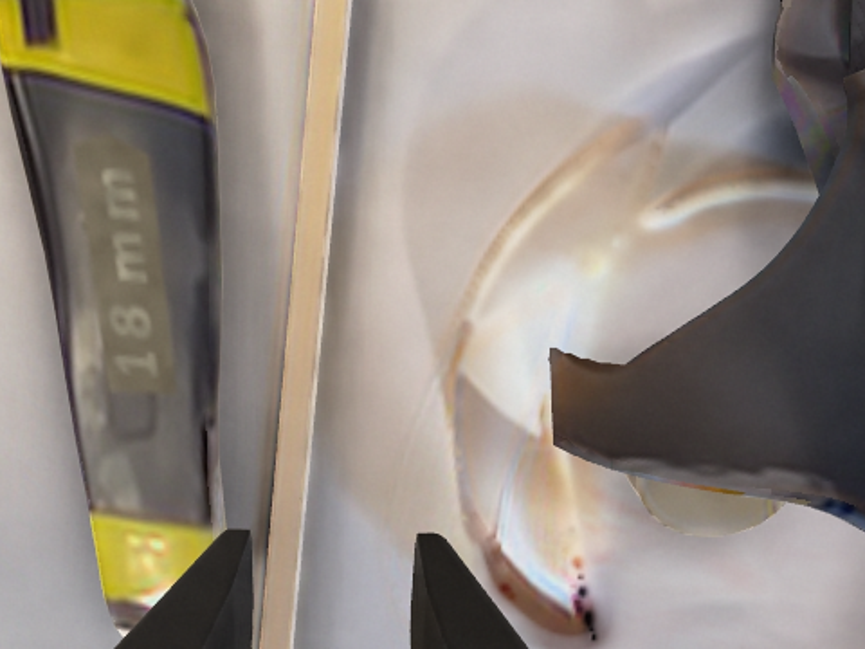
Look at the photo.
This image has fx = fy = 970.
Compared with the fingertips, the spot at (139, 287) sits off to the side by 0.04 m to the left.
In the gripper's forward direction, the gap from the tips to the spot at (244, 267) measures 0.10 m.
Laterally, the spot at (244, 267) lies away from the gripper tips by 0.02 m to the left.
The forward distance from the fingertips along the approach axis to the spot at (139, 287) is 0.08 m.
